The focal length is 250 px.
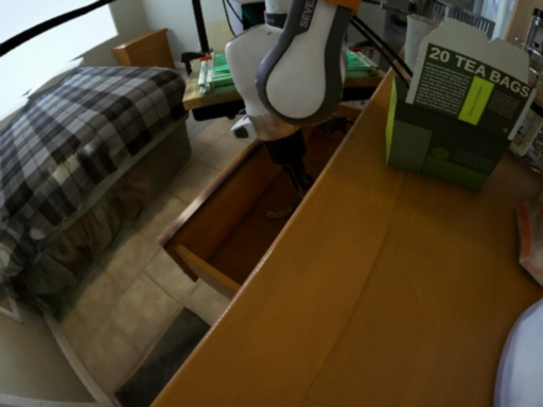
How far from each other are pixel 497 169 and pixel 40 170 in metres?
1.403

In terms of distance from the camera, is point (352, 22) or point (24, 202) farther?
point (24, 202)

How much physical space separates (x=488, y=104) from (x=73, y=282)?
1.693 meters

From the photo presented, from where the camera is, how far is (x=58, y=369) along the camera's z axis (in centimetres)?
62.0

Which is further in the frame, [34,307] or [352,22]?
[34,307]

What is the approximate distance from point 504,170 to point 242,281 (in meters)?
0.479

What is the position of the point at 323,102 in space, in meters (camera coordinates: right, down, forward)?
(0.054, -0.104, 0.237)

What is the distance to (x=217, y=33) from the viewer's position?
1.067 meters

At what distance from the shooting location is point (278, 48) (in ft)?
0.712

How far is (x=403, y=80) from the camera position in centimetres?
22.3

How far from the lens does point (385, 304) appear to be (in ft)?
0.549

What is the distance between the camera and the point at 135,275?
1127 millimetres

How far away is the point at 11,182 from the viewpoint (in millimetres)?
701

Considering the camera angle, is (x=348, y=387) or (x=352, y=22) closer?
(x=348, y=387)

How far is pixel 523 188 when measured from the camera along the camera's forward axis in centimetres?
22.2

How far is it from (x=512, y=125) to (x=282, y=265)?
0.850 ft

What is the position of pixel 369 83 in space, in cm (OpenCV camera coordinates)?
(29.1, -35.7, 63.7)
